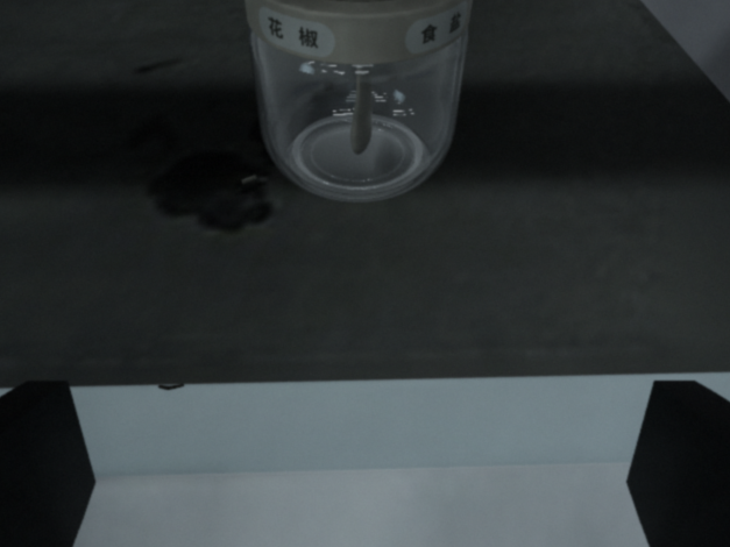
For the surface at (552, 497) and the clear lidded container @ (356, 126), whose distance to the camera is larger? Answer in JSON. Answer: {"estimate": "clear lidded container @ (356, 126)"}
Distance from camera: which is greater, the surface at (252, 455) or the surface at (261, 1)? Answer in JSON. Answer: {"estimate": "surface at (261, 1)"}
Can you tell me which is farther away, the surface at (274, 172) or the surface at (480, 457)? Answer in JSON. Answer: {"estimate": "surface at (274, 172)"}
Seen from the camera, which is farther off, the surface at (33, 410) or the surface at (560, 478)? Answer in JSON. Answer: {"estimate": "surface at (560, 478)"}
How far from the surface at (261, 1) is the clear lidded container @ (356, 126)? [millimetres] Answer in JSON. Answer: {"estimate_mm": 49}
